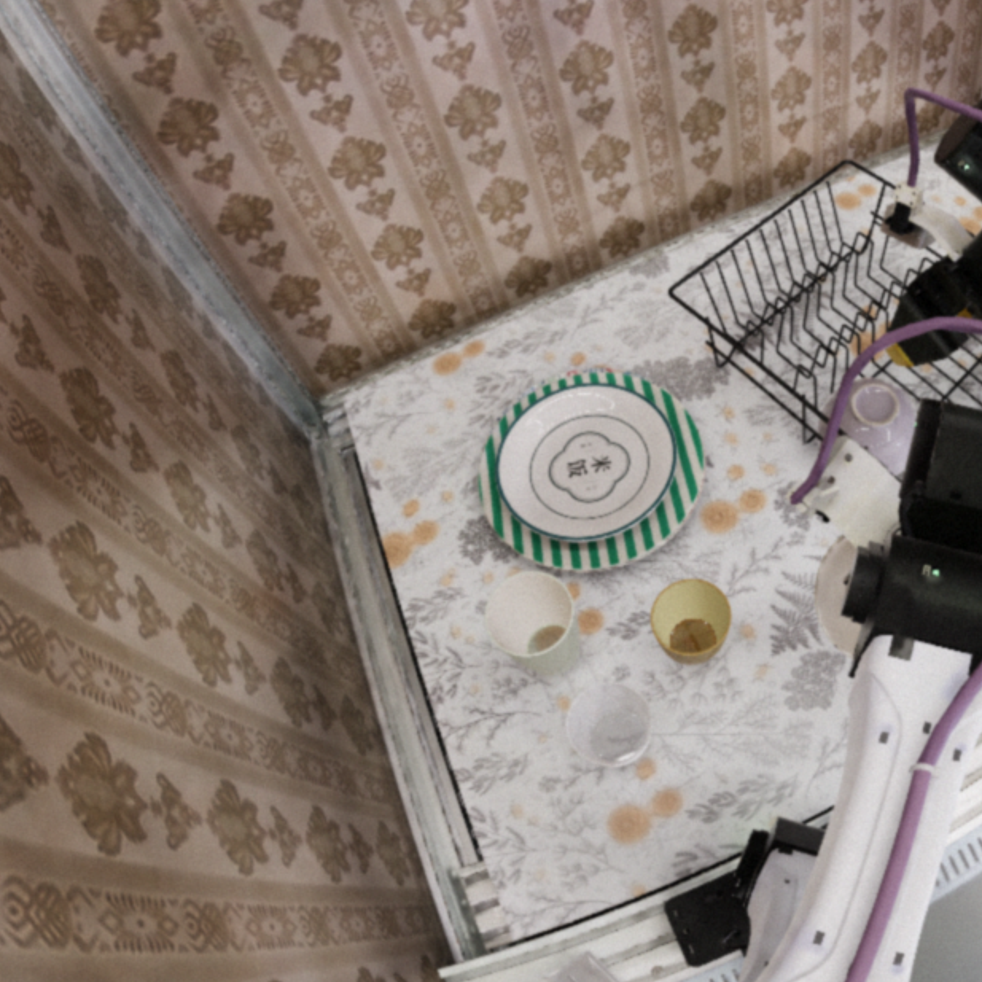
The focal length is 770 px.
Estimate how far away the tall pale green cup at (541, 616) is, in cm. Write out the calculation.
Real span: about 8.0 cm
Opposite edges: (511, 657), (564, 585)
Apparent span = sqrt((564 - 511)^2 + (657 - 585)^2) = 89 px
Distance from the camera = focal length * real span / apparent span = 770 * 8.0 / 89 = 69.2 cm
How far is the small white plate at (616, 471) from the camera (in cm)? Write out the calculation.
Real span: about 19.9 cm
Opposite edges: (495, 462), (676, 462)
Apparent span = 676 - 495 = 181 px
Distance from the camera = focal length * real span / apparent span = 770 * 19.9 / 181 = 84.7 cm
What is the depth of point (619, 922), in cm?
59.6
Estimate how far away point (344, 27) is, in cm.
69.2
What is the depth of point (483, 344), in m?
1.01
